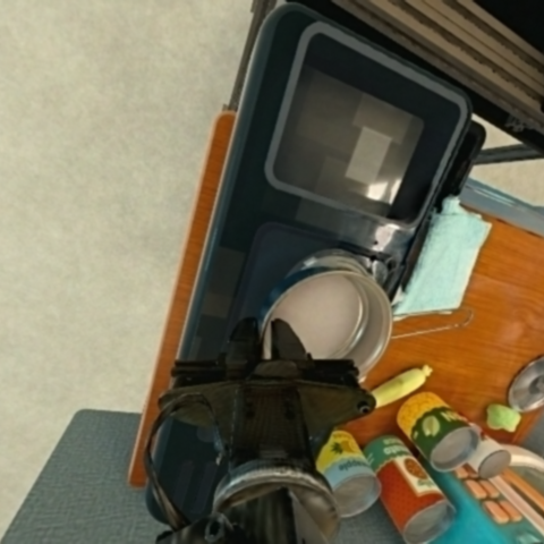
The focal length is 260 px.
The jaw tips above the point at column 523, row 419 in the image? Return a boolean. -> True
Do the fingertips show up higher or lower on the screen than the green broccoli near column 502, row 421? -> Higher
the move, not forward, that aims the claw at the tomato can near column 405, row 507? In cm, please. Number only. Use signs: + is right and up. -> 15.9, -23.6
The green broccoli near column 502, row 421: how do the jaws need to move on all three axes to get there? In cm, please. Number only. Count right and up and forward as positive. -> 33.3, -20.4, 11.3
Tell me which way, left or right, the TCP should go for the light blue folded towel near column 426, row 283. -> right
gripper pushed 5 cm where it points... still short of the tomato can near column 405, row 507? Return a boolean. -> False
